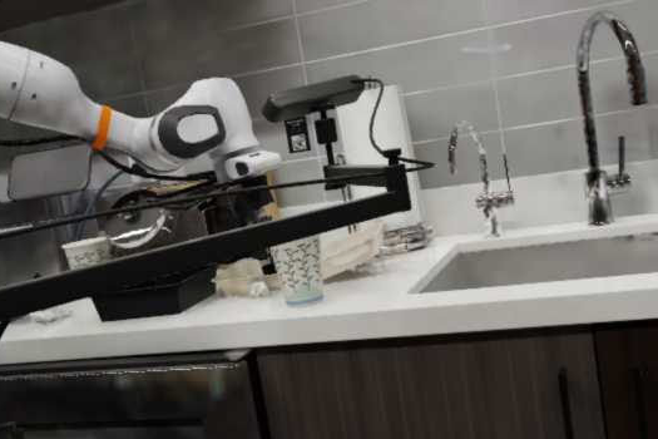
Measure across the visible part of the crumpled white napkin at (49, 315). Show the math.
True span ≈ 7.0 cm
Edges: (31, 318), (71, 312)
Span in the image = √((71 − 31)² + (318 − 312)²) = 40 px
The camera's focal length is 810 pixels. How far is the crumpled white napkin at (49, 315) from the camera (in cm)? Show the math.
Distance = focal length × true span ÷ span in the image = 810 × 7.0 ÷ 40 = 141.8 cm
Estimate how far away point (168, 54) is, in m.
1.866
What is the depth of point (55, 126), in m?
1.252
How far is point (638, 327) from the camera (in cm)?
105.6
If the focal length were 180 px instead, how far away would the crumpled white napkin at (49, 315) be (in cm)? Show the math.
Distance = focal length × true span ÷ span in the image = 180 × 7.0 ÷ 40 = 31.5 cm
